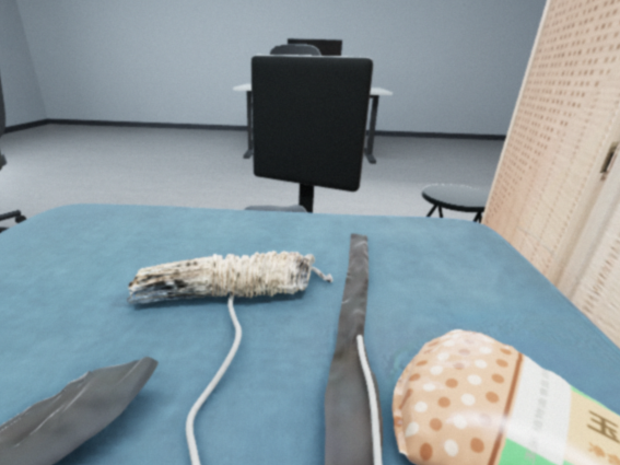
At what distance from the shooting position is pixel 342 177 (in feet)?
4.059

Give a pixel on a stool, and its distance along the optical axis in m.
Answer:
[459, 199], 1.541 m

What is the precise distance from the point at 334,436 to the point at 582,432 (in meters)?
0.133

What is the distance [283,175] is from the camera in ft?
4.322

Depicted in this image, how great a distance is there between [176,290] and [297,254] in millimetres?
127

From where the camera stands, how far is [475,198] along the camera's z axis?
1.562 metres

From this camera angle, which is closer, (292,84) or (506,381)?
(506,381)

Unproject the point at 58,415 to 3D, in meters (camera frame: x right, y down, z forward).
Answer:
(-0.151, 0.109, 0.204)

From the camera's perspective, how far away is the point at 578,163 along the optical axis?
56.7cm

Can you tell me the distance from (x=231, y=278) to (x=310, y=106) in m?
0.970

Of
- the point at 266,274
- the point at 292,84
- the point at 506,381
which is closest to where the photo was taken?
the point at 506,381

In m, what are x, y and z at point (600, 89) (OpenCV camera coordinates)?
(0.438, -0.218, 0.543)

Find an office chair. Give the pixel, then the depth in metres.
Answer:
(313, 139), 1.220 metres

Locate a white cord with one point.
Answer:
(195, 453)

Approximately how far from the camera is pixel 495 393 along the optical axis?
0.697 feet

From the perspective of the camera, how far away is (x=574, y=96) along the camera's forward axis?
2.046ft

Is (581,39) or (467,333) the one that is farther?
(581,39)

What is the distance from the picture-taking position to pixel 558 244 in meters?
0.584

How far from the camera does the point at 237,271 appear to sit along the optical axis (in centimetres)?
33.9

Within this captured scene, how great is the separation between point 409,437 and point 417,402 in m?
0.020
